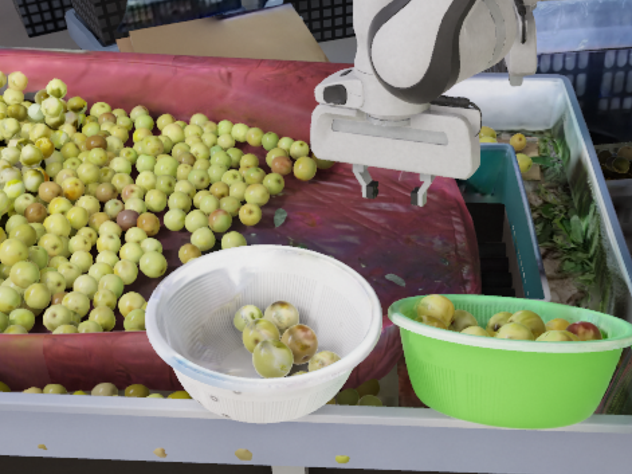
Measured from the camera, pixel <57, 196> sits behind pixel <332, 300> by 0.31 meters.
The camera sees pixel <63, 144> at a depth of 1.56 meters.
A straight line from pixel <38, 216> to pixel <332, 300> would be 0.51 meters long.
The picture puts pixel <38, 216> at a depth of 1.37 meters.
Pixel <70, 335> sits 1.12 meters from the camera.
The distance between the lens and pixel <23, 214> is 1.38 meters.
